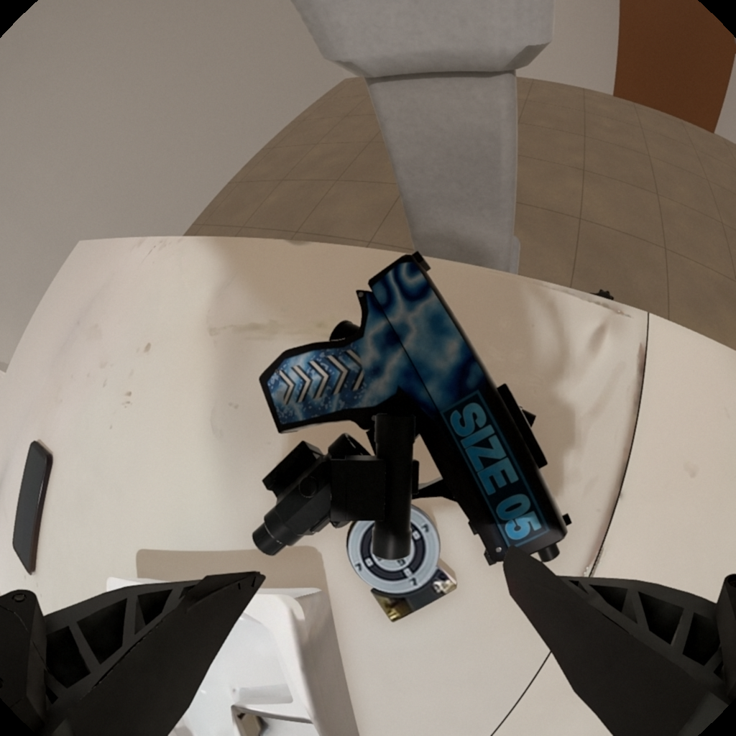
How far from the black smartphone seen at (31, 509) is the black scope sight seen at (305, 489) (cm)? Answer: ~38.9 centimeters
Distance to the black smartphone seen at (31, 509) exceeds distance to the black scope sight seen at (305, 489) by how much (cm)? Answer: About 8.4 centimeters.
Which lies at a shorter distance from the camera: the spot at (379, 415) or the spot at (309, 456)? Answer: The spot at (379, 415).
